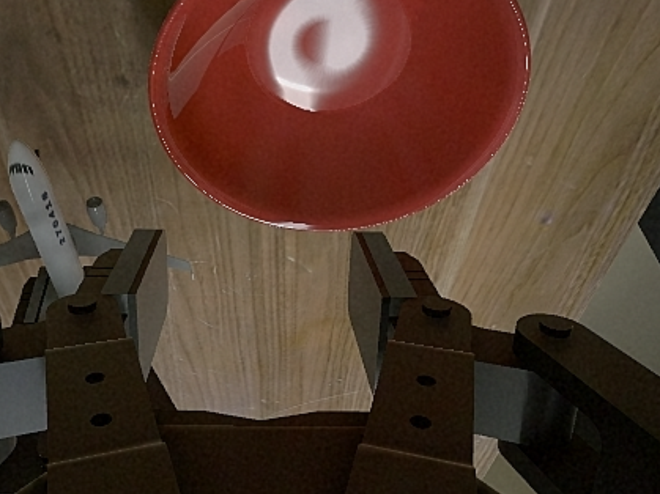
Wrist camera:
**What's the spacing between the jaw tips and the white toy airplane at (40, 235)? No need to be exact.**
It's 0.17 metres.

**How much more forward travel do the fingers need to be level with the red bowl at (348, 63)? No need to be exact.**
Still 0.20 metres.

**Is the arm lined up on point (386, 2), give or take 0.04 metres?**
no

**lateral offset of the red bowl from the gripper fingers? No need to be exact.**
It comes to 0.05 metres to the right.

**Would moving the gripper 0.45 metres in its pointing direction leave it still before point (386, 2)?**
no

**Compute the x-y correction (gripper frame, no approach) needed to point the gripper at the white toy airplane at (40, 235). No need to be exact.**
It's 0.10 metres to the left and 0.04 metres down in the gripper's frame.

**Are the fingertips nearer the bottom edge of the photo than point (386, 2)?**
Yes.

